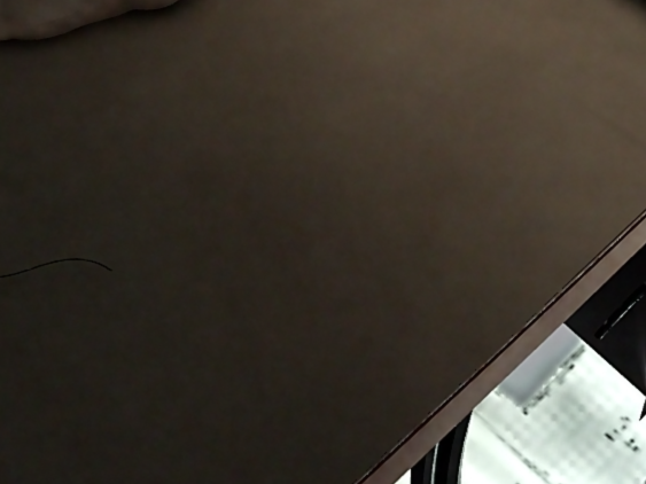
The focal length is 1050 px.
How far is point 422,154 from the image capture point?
24.9 cm

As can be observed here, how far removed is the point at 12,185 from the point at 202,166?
43 millimetres

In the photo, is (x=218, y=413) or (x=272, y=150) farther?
(x=272, y=150)

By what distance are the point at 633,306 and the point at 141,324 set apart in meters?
0.433

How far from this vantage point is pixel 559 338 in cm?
109.0

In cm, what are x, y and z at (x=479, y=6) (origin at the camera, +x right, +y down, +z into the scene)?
(4.2, -6.4, 28.1)

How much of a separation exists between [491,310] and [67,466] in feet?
0.301

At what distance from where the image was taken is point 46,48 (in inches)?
10.57

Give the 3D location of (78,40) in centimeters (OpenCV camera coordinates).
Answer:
(-6.3, -5.2, 27.0)

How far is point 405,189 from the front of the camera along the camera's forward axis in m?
0.242

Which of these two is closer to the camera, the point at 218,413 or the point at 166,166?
the point at 218,413

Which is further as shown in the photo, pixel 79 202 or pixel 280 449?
pixel 79 202

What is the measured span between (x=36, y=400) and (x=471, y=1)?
0.155 m

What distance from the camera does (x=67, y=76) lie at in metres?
0.263

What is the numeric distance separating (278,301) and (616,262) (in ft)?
0.269

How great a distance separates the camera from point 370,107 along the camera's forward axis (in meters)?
0.258

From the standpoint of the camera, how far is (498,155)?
24.9cm

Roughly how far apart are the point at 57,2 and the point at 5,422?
0.117 m

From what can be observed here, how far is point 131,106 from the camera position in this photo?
25.7 centimetres

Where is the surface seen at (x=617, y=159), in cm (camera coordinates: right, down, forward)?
(7.0, -2.0, 24.8)

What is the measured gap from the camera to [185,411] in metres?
0.208
